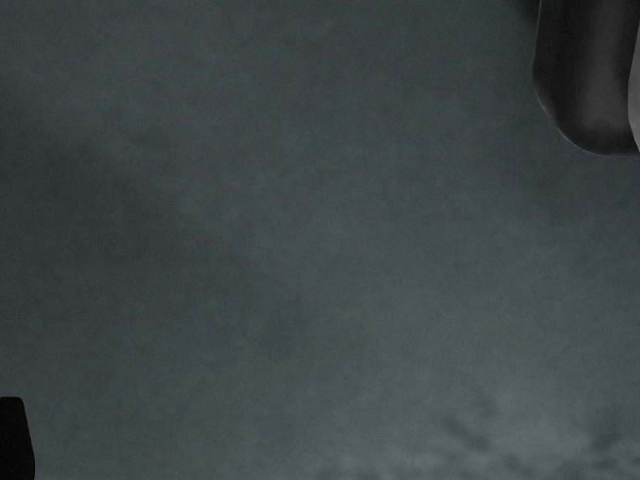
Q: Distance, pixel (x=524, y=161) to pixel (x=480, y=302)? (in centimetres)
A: about 8.5 centimetres
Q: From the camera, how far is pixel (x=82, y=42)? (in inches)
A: about 16.1 inches
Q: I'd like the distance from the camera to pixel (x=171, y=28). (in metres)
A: about 0.409 metres
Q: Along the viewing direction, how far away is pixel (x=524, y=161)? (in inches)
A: about 17.9 inches
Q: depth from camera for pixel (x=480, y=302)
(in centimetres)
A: about 49.6 centimetres
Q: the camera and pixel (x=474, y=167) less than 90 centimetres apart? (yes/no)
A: yes
